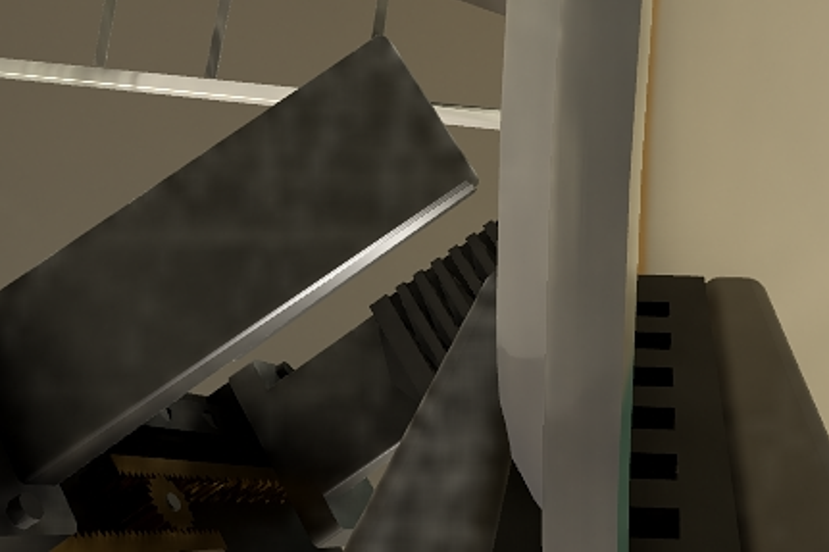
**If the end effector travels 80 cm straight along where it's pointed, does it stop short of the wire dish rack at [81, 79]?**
Nope.

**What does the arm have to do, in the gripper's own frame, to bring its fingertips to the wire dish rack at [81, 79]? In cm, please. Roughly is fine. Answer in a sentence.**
Go 19 cm to the left, 5 cm down and 33 cm forward.

